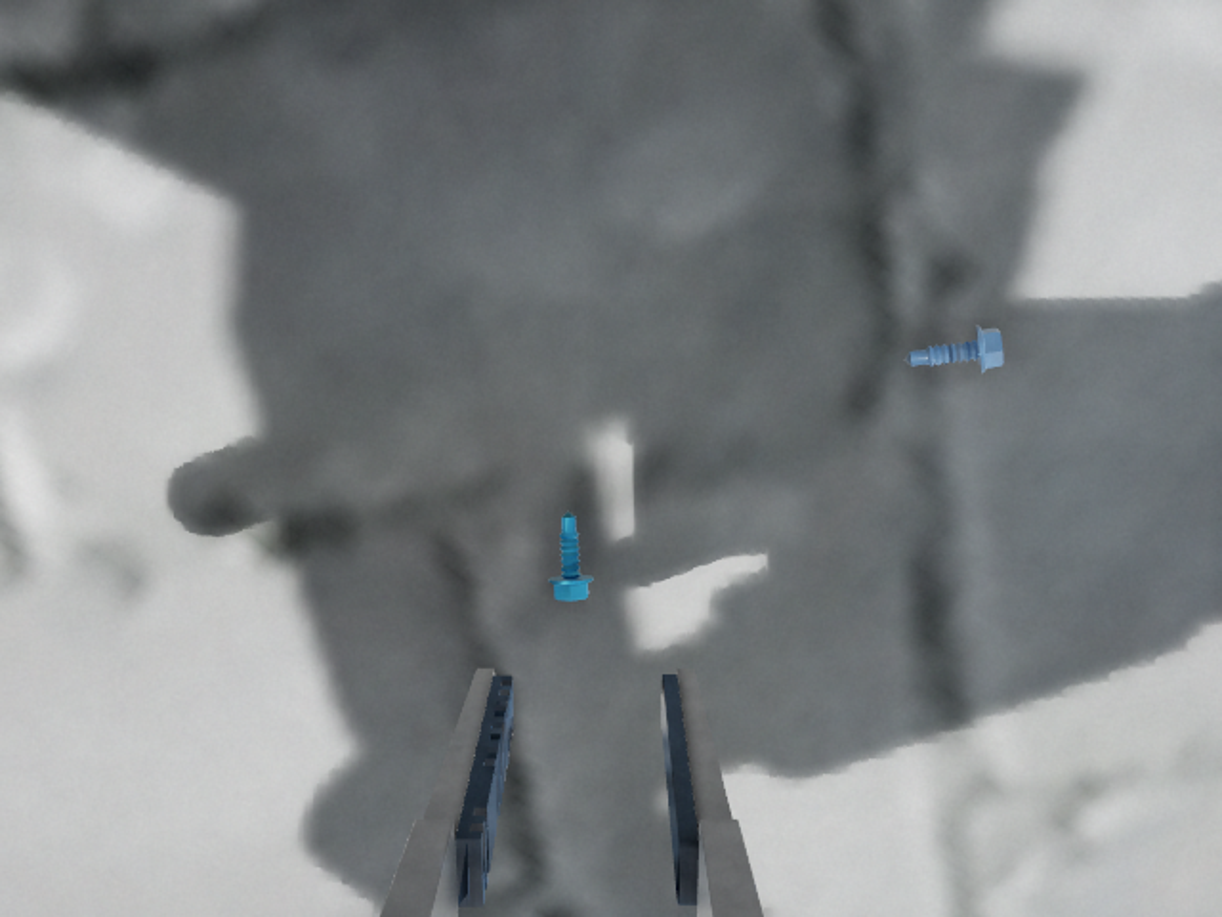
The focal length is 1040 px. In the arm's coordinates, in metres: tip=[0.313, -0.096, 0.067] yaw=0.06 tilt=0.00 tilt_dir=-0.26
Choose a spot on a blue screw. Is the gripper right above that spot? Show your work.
Blue screw: pixel (568, 585)
Spot straight below the gripper: (589, 604)
Error right in the image ≈ -0.004 m
Error up in the image ≈ 0.009 m
Image right, in the arm's axes = (cos(yaw), sin(yaw)) = (cos(0.06), sin(0.06)) = (0.998, 0.060)
Image up, in the arm's axes = (-sin(yaw), cos(yaw)) = (-0.060, 0.998)
Move = error right × image right + error up × image up = -0.004 × (0.998, 0.060) + 0.009 × (-0.060, 0.998) = (-0.005, 0.009) m
New position = tip + move = (0.313, -0.096) + (-0.005, 0.009) = (0.308, -0.087) m
Distance to move = √((-0.005)² + 0.009²) = 0.010 m
Lined up (within 0.02 m)? 0.010 < 0.02, so yes
